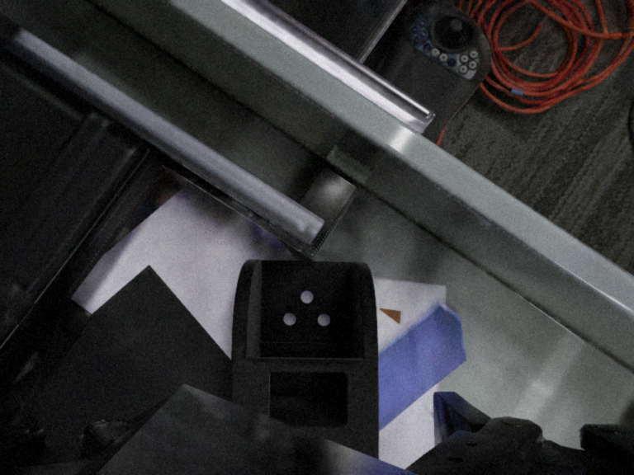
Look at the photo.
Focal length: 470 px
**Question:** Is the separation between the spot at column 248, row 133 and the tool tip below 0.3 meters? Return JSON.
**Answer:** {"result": true}

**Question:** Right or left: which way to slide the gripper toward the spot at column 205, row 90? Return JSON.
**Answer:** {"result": "left"}

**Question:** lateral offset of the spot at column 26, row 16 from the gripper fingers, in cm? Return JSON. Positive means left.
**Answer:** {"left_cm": 12.2}

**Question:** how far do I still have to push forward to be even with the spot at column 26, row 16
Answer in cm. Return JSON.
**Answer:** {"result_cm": 2.3}

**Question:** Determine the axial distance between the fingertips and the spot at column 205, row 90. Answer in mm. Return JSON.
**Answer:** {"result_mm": 24}

